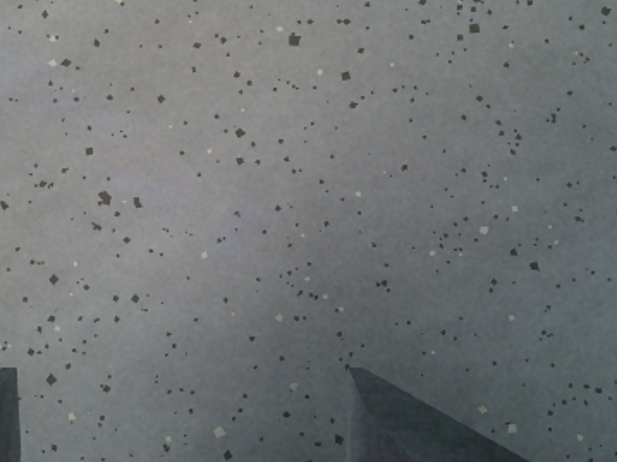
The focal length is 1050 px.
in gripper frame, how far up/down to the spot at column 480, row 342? The up/down move of the end effector in its own frame that lines it up with the spot at column 480, row 342 is 34 millimeters down.
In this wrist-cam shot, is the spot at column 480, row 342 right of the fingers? Yep.
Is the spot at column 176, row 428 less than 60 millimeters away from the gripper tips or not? Nope.
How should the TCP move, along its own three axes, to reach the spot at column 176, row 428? In gripper coordinates, the offset from the fingertips to the spot at column 176, row 428 is 7 millimeters left, 50 millimeters down and 94 millimeters forward.
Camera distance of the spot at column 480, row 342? The z-distance from the camera to the spot at column 480, row 342 is 217 millimeters.
